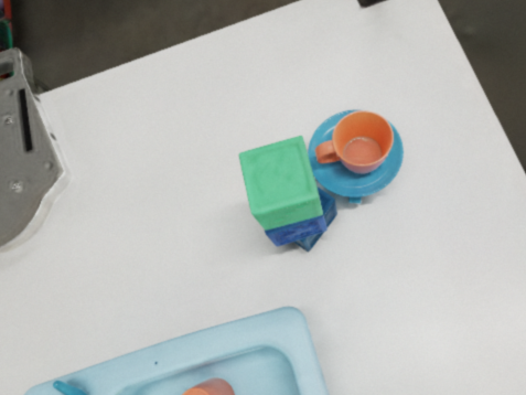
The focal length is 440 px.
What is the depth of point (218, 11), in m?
1.525
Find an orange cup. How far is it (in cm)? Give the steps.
Location: (365, 140)
Edges: (342, 163), (382, 116)
Apparent size = √((382 - 342)² + (163 - 116)²) = 62 px
True size ≈ 6.0 cm
Distance from the camera = focal length · true size / apparent size = 440 · 6.0 / 62 = 42.6 cm
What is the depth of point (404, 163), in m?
0.500
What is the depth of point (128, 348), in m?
0.488
